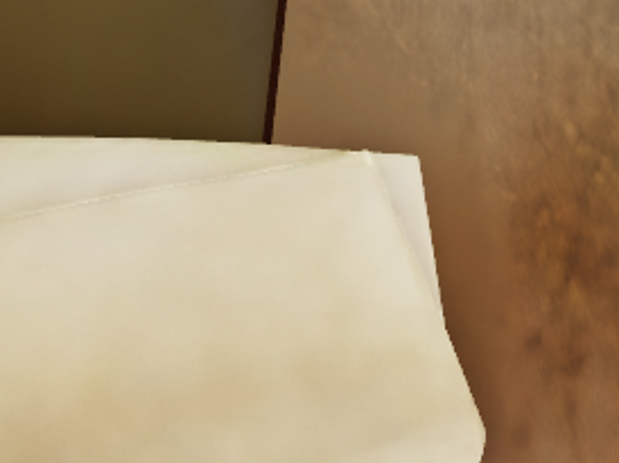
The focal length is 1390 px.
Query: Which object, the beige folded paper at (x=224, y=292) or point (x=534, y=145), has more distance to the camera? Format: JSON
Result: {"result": "point (x=534, y=145)"}
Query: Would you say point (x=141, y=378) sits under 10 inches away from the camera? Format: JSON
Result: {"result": false}
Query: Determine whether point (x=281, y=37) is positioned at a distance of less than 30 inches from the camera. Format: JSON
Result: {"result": true}
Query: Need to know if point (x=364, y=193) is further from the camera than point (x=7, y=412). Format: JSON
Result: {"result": true}
